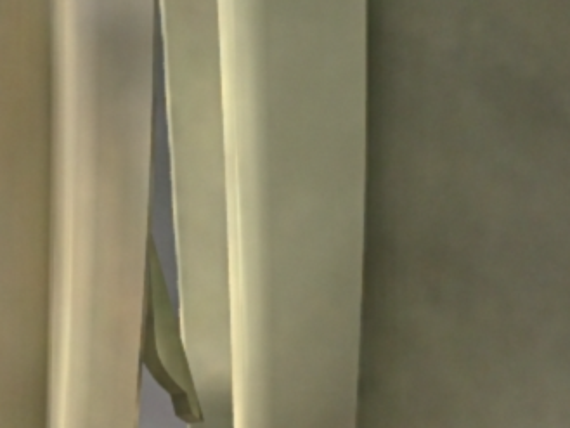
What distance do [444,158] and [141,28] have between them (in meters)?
0.028

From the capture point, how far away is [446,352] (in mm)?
106

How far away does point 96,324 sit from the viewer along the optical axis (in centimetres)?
10.9

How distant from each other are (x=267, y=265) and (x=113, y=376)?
0.034m

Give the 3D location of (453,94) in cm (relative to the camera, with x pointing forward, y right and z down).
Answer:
(9.3, 1.4, -1.0)

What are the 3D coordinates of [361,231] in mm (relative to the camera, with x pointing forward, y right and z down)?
(82, 5, 1)

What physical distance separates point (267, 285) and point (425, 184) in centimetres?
1.9

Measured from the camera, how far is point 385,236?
0.097 meters

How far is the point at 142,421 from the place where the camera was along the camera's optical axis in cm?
53.4

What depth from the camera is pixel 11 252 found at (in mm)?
115

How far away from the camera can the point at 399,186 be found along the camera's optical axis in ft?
0.311

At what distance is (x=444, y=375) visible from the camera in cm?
10.8

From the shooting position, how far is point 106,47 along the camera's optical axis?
98mm

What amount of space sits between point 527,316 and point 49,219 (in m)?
0.047

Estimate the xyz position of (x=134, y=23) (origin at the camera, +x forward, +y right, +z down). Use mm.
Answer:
(98, -13, -16)

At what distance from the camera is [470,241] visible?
10.0 centimetres
